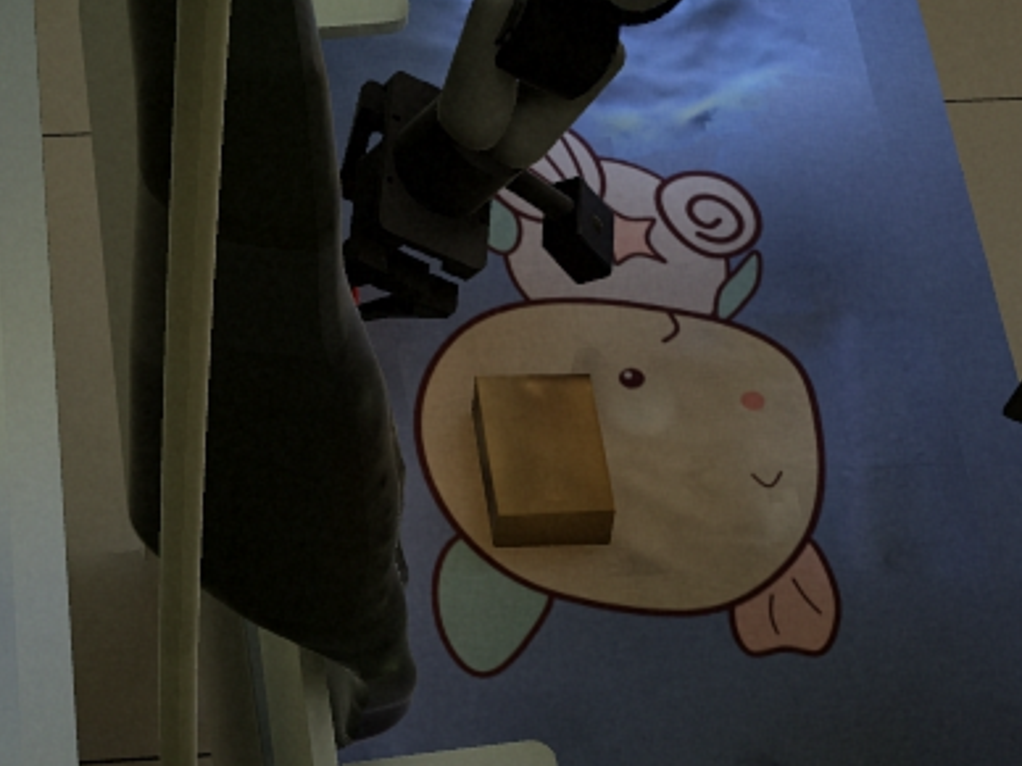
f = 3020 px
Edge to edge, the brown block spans 0.2 feet.
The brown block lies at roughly 5.1 feet from the camera.
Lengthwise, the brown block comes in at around 0.3 feet.
